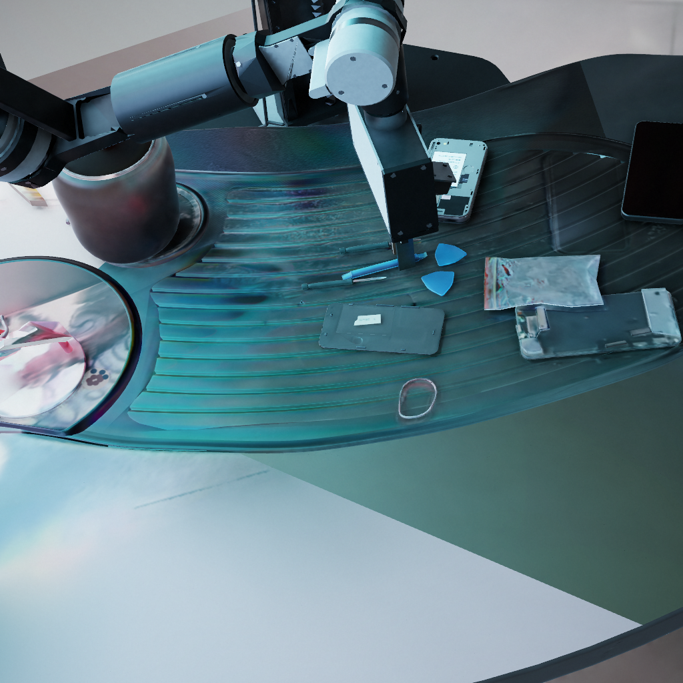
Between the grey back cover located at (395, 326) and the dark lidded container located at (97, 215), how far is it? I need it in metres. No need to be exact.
0.3
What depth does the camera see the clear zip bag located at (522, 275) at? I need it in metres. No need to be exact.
1.5
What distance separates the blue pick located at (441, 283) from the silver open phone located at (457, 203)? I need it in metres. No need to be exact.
0.1
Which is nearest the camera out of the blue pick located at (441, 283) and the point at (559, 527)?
point at (559, 527)
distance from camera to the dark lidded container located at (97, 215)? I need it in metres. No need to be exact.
1.5
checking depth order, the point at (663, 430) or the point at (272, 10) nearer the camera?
point at (663, 430)
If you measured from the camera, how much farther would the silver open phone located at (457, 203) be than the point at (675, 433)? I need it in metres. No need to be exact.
0.2
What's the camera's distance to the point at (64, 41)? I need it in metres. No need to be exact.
2.9
